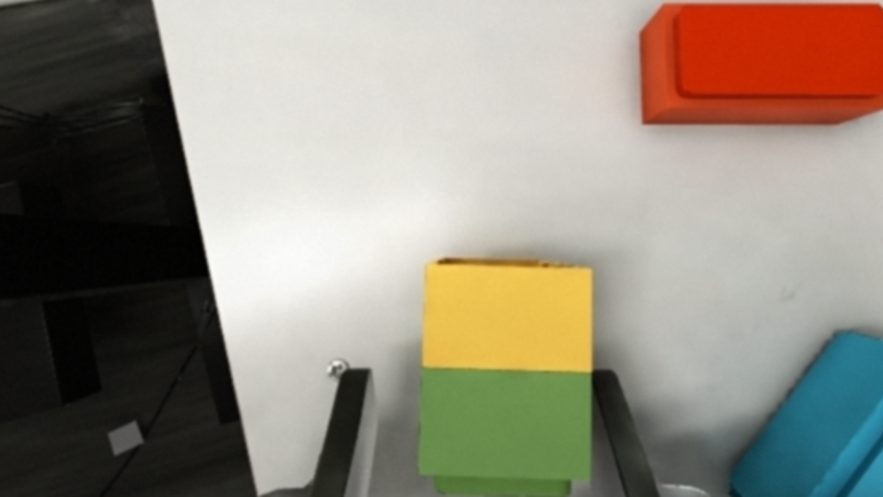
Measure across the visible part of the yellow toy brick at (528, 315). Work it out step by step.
Physical size: about 3.2 cm
Edge pixels: (423, 312), (591, 317)
Apparent size = sqrt((591 - 423)^2 + (317 - 312)^2) = 168 px
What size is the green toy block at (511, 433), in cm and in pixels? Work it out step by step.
Physical size: about 3.2 cm
Edge pixels: (419, 430), (591, 436)
Apparent size = sqrt((591 - 419)^2 + (436 - 430)^2) = 172 px
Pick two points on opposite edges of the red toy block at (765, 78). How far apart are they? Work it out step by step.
Physical size: about 3.7 cm
Edge pixels: (765, 3), (765, 124)
Apparent size = 124 - 3 = 121 px
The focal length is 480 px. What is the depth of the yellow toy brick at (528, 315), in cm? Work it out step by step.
Depth = focal length * physical size / apparent size = 480 * 3.2 / 168 = 9.1 cm
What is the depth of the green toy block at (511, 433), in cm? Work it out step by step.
Depth = focal length * physical size / apparent size = 480 * 3.2 / 172 = 8.9 cm
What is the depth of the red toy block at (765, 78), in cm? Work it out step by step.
Depth = focal length * physical size / apparent size = 480 * 3.7 / 121 = 14.7 cm
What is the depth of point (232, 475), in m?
0.96
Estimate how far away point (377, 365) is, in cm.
15.2
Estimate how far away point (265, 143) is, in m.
0.16
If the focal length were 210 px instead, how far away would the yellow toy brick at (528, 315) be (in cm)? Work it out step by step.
Depth = focal length * physical size / apparent size = 210 * 3.2 / 168 = 4.0 cm
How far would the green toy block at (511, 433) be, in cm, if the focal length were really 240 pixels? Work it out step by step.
Depth = focal length * physical size / apparent size = 240 * 3.2 / 172 = 4.5 cm
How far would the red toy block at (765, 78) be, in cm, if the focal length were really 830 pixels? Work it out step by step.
Depth = focal length * physical size / apparent size = 830 * 3.7 / 121 = 25.4 cm
